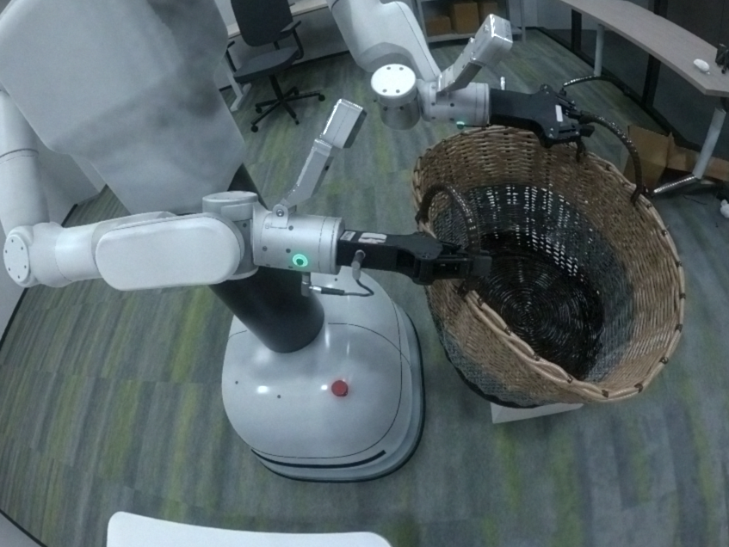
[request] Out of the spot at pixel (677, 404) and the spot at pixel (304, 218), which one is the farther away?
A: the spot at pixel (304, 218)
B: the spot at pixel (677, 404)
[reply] B
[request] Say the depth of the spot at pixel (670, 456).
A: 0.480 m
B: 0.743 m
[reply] B
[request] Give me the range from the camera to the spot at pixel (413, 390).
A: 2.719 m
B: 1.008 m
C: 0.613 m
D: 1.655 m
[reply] B
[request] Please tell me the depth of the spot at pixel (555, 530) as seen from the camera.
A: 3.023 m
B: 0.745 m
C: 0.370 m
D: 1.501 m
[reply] B
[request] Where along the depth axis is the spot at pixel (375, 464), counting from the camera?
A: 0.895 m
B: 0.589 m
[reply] A
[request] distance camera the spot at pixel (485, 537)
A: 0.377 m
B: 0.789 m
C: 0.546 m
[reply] B
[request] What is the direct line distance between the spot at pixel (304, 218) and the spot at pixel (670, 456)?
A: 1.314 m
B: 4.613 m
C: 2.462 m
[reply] A
